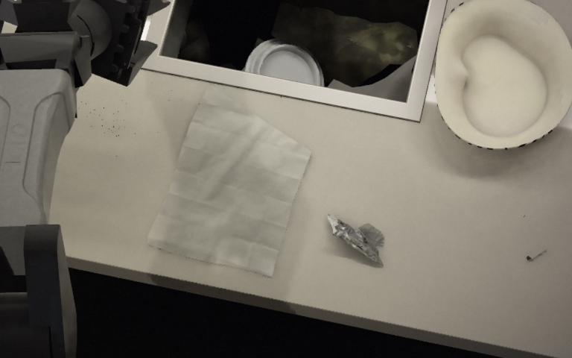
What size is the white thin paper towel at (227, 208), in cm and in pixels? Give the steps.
True span ~ 15.6 cm
Opposite edges: (207, 262), (261, 119)
Span in the image = sqrt((261 - 207)**2 + (262 - 119)**2) = 153 px
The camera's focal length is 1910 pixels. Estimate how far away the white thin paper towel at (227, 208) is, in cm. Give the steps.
Depth = focal length * true span / span in the image = 1910 * 15.6 / 153 = 194.7 cm
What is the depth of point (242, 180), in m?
1.87
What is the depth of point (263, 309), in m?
2.07
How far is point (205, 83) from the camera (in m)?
1.92
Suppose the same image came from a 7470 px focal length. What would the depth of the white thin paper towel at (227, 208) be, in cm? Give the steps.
Depth = focal length * true span / span in the image = 7470 * 15.6 / 153 = 761.6 cm
